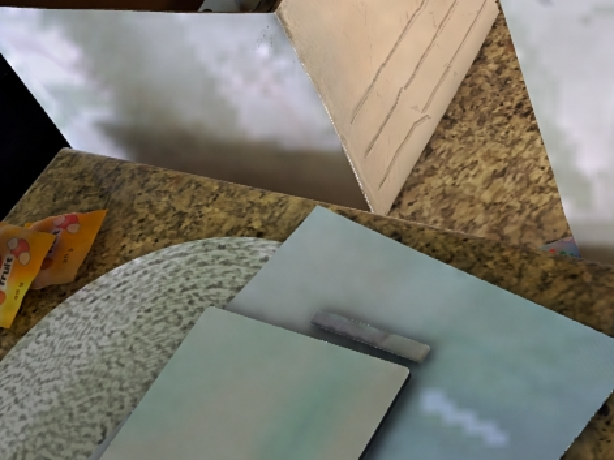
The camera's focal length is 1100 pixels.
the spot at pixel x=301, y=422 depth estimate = 30.4 inches.
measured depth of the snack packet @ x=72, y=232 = 39.6 inches.
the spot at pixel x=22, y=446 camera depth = 34.6 inches.
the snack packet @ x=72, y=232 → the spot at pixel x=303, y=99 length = 9.6 inches.
